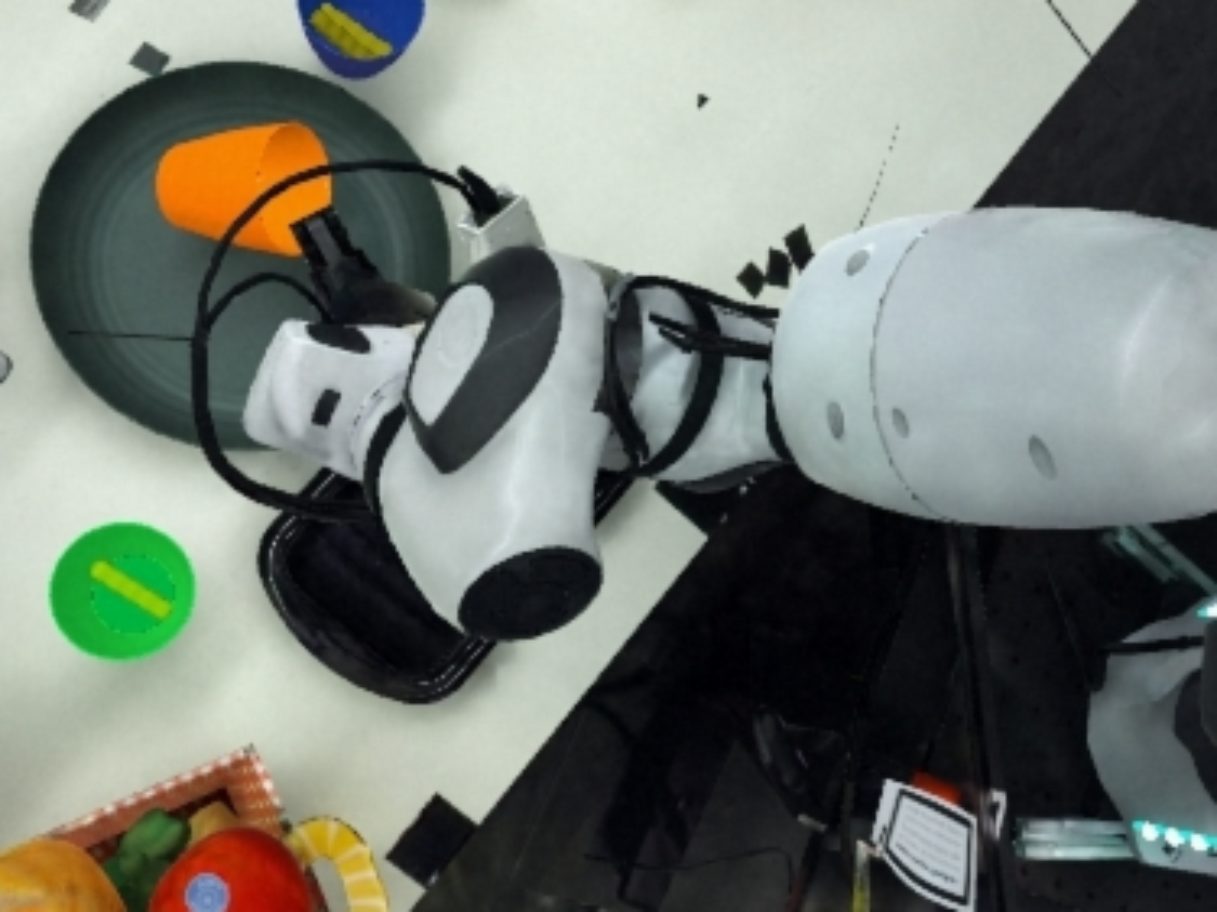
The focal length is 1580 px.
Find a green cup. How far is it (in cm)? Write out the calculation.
Pixel: (111, 624)
Edges: (48, 592), (194, 592)
Apparent span = 194 - 48 = 146 px
True span ≈ 8.1 cm
Distance = focal length × true span / apparent span = 1580 × 8.1 / 146 = 87.7 cm
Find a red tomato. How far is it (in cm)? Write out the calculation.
Pixel: (251, 874)
Edges: (150, 902), (311, 902)
Apparent span = 311 - 150 = 161 px
True span ≈ 8.3 cm
Distance = focal length × true span / apparent span = 1580 × 8.3 / 161 = 81.5 cm
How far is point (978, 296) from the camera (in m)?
0.490
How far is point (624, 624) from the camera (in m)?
1.050
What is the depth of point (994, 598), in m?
1.071
